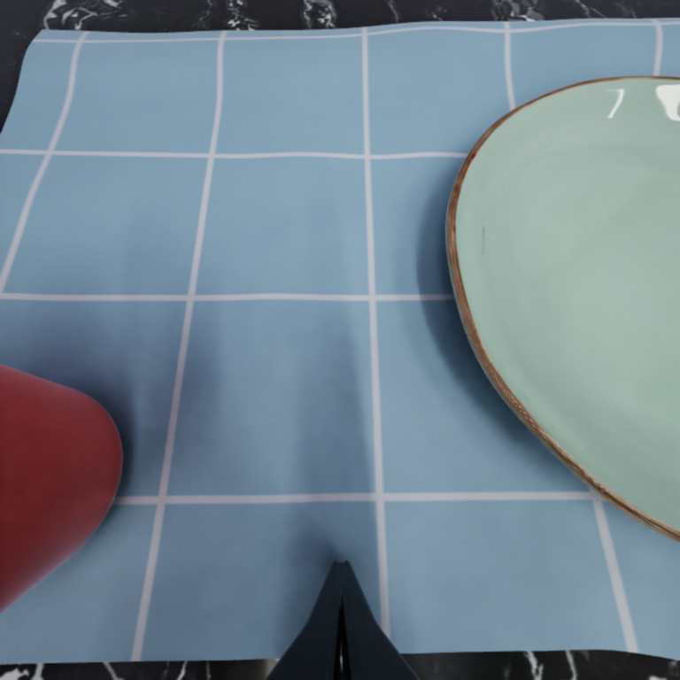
(1) Is the spot at (584,542) nearer the camera than the spot at (102,283), or is it the reverse?
Solution: the spot at (584,542)
(2) For this image, determine the depth of the spot at (220,480).
Solution: about 10.5cm
(3) For the log: distance between the spot at (627,377) and the spot at (392,266)?
Solution: about 10.3cm
(4) what is distance of the spot at (659,381) to the camera
Solution: about 10.7cm
(5) Depth of the spot at (470,392) from the viewer?
Solution: about 11.4cm
(6) Give me the direct distance from the spot at (470,392) to the spot at (102,283).
Solution: about 17.0cm
(7) What depth does the camera see the spot at (627,377) at?
Solution: about 10.7cm
(8) Find the depth of the spot at (392,266).
Solution: about 13.0cm
